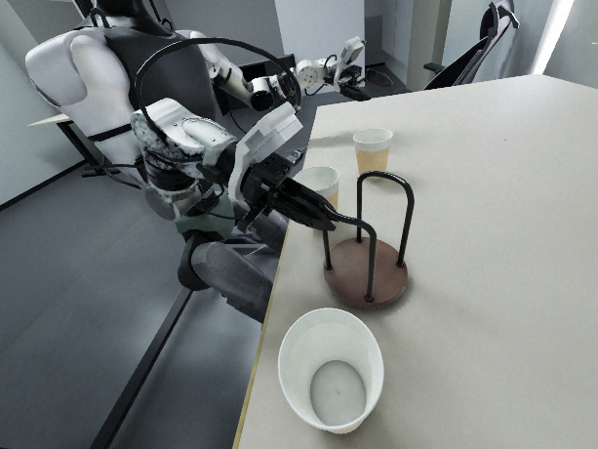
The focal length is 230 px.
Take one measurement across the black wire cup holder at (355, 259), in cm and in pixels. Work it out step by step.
Real size ≈ 15.3 cm
Edge pixels: (366, 172), (366, 308)
Size in the image = 308 - 172 = 136 px
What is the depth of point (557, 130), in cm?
49.3
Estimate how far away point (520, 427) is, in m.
0.17
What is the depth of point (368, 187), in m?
0.45
